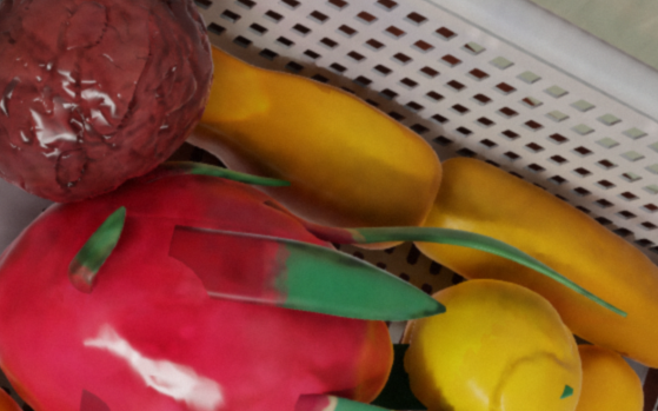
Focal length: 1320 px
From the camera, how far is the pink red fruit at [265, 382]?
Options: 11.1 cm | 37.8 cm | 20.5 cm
37.8 cm
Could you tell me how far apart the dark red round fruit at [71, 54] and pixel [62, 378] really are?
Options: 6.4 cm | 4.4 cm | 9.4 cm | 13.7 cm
9.4 cm
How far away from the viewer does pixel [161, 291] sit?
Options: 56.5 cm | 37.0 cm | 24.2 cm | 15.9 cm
37.0 cm
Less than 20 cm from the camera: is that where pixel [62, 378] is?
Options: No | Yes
No
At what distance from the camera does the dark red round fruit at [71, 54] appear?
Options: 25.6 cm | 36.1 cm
36.1 cm
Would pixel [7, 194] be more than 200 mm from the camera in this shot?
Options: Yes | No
Yes
